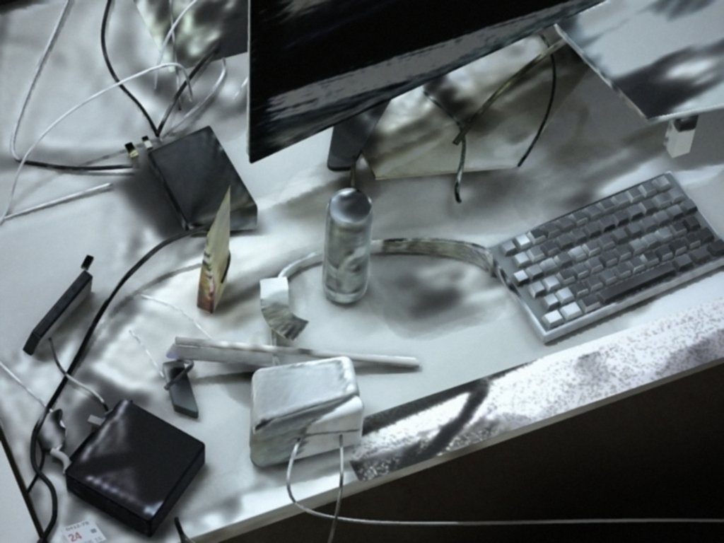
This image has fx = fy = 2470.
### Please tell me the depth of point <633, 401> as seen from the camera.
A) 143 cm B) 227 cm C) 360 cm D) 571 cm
C)

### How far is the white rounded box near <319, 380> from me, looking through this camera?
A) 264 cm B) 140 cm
A)

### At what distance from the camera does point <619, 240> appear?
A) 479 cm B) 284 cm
B)

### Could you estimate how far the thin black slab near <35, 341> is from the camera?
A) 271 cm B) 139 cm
A)

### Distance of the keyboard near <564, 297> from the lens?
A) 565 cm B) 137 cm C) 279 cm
C)

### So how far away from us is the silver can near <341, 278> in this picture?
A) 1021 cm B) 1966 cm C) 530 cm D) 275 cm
D)

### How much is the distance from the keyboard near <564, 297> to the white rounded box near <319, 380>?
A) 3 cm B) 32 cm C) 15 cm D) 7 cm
B)

